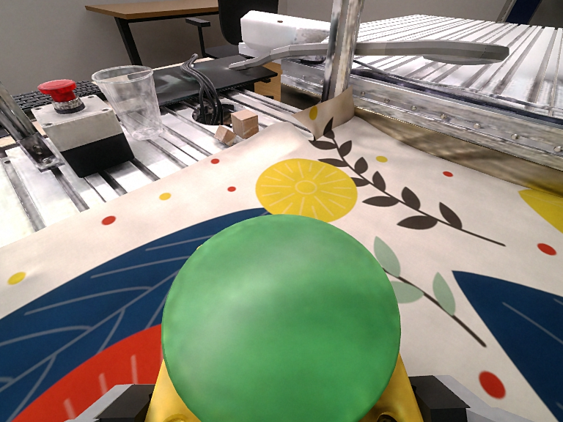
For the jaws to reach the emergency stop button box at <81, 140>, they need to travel 9.3 inches to the left, 6.7 inches up and 7.2 inches forward.
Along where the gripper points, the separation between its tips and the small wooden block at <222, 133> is 9.9 inches.
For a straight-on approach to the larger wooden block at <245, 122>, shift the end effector 2.2 inches to the left and 9.1 inches up.
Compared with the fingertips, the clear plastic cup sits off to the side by 8.2 inches to the left.
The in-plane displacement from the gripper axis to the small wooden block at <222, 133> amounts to 3.5 inches to the left and 8.3 inches up.
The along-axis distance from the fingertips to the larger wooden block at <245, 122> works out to 10.2 inches.
